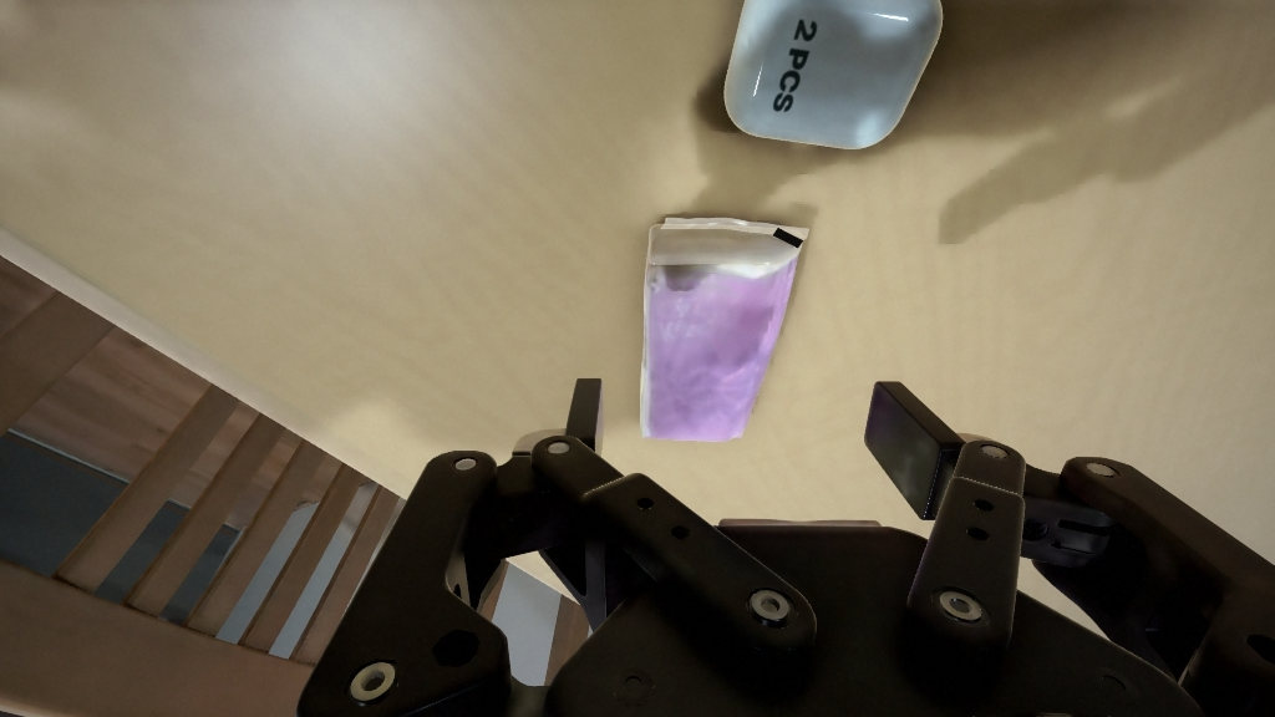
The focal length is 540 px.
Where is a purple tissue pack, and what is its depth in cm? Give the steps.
Location: (701, 377)
Endpoints: (643, 323), (778, 337)
Size in the image = sqrt((778 - 643)^2 + (337 - 323)^2) = 136 px
Physical size: about 5.6 cm
Depth = focal length * physical size / size in the image = 540 * 5.6 / 136 = 22.2 cm
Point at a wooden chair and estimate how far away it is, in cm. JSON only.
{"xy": [146, 671], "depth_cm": 37.1}
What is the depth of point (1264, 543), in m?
0.391
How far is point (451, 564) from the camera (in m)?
0.086
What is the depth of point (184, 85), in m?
0.166
